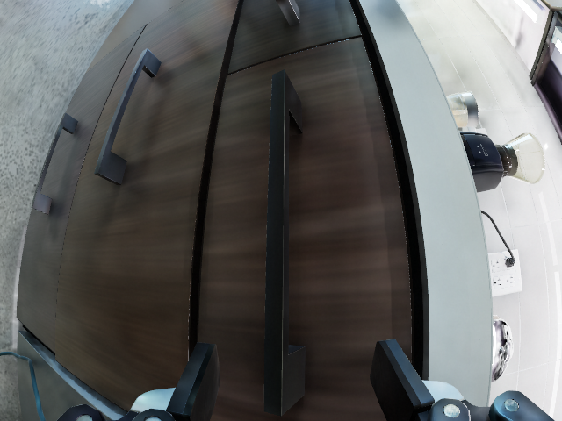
Please state the horizontal and vertical adjustment that aligns the gripper's axis with the teal cord at (33, 384). Report lengths in centimeters.
Answer:
37.5 cm to the left, 22.0 cm down
Which way should I jog the tool to line it up with the spot at (317, 202), left or right?
Answer:
right
teleop check: sideways distance from claw to the spot at (107, 292), in centimeters?
Answer:
19.4 cm to the left
Left or right of the claw is the spot at (193, 203)?
Answer:
left
In the wrist camera's image, what's the vertical gap between the spot at (317, 202) and the gripper's pointing direction, in centimeters?
Answer:
4.9 cm up
